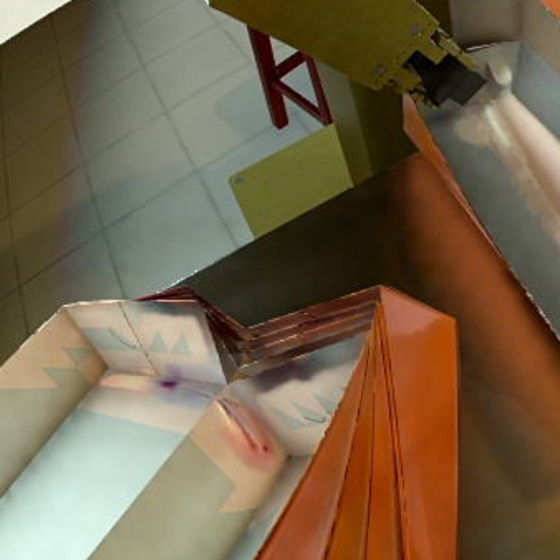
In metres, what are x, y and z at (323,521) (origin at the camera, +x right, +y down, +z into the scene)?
(0.010, 0.065, 0.134)

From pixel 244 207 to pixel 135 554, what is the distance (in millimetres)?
777

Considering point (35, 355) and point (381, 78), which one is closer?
point (381, 78)

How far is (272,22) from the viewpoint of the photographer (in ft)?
0.525

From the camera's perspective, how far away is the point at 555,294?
0.837 ft

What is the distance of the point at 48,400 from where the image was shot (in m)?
0.264

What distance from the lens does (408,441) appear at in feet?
0.556

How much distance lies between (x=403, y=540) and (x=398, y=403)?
0.152 feet

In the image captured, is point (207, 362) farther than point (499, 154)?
No

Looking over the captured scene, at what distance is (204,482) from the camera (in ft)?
0.716

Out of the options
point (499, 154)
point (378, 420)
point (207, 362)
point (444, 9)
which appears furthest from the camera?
point (444, 9)

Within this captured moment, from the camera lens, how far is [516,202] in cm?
28.4

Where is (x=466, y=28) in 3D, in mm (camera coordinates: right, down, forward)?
(112, -151, 284)

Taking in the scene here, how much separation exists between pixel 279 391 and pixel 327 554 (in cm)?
10.4

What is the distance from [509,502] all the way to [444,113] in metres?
0.239

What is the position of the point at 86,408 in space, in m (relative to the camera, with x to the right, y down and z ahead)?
(-0.103, 0.070, 0.269)

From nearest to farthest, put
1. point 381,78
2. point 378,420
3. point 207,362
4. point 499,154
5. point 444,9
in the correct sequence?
1. point 378,420
2. point 381,78
3. point 207,362
4. point 499,154
5. point 444,9

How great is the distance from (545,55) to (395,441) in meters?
0.243

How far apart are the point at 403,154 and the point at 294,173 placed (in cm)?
35.8

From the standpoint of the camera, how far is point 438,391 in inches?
7.63

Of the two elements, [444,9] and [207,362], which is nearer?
[207,362]

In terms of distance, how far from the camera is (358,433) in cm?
15.4

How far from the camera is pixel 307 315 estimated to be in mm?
231
